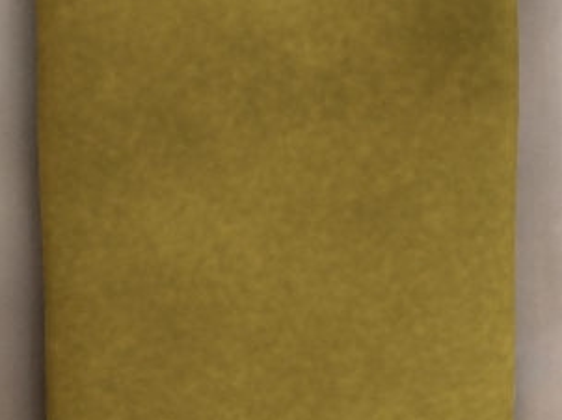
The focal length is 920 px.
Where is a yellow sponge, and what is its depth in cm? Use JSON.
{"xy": [293, 103], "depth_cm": 12.9}
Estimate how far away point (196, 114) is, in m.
0.128
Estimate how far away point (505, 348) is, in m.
0.132
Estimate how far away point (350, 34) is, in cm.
12.8
